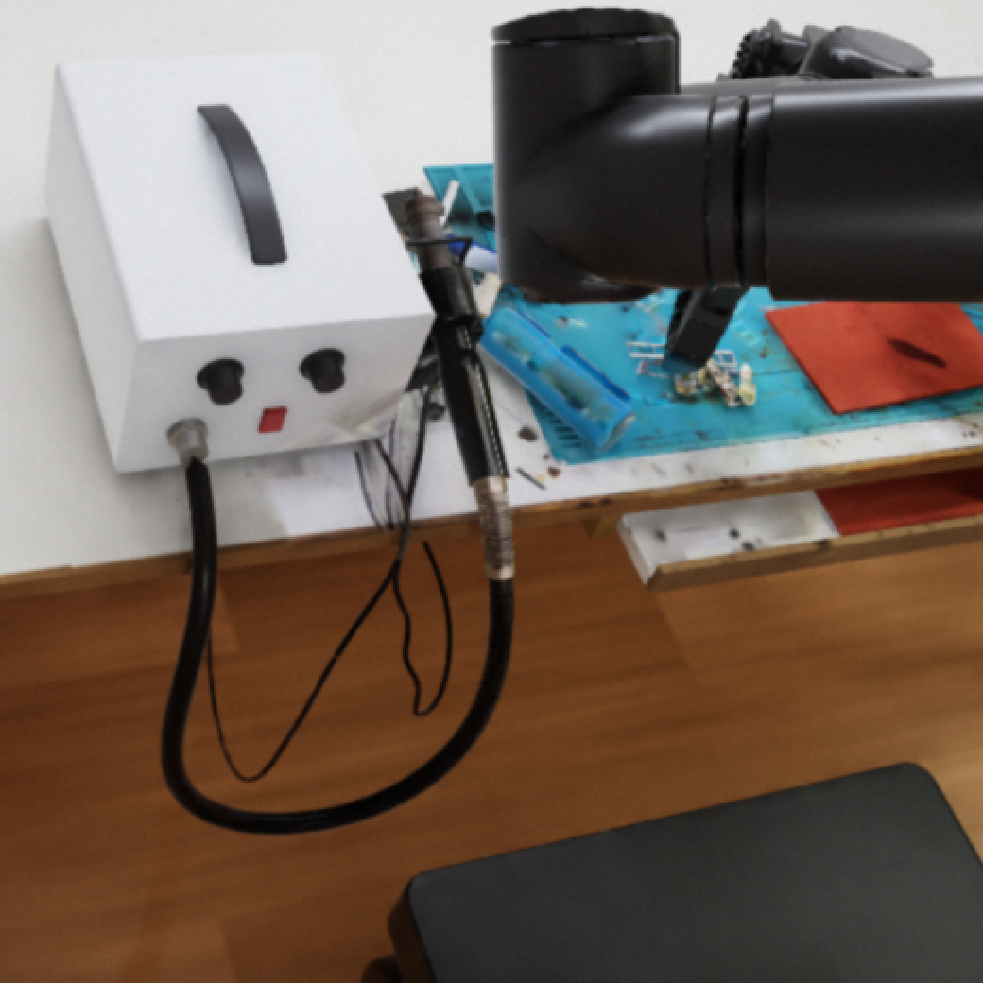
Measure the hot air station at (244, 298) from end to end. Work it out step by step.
True span ≈ 27.3 cm
Edge pixels: (212, 57), (265, 453)
Span in the image = √((265 - 212)² + (453 - 57)²) = 400 px
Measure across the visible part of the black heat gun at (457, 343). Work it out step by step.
True span ≈ 16.2 cm
Edge pixels: (438, 244), (486, 493)
Span in the image = √((486 - 438)² + (493 - 244)²) = 254 px
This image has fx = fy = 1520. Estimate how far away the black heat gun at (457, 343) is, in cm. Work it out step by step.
Distance from the camera = focal length · true span / span in the image = 1520 · 16.2 / 254 = 96.9 cm
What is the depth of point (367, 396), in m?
0.971
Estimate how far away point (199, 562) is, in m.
0.910
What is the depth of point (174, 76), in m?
1.015
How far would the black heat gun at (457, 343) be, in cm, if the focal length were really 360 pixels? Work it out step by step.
Distance from the camera = focal length · true span / span in the image = 360 · 16.2 / 254 = 23.0 cm
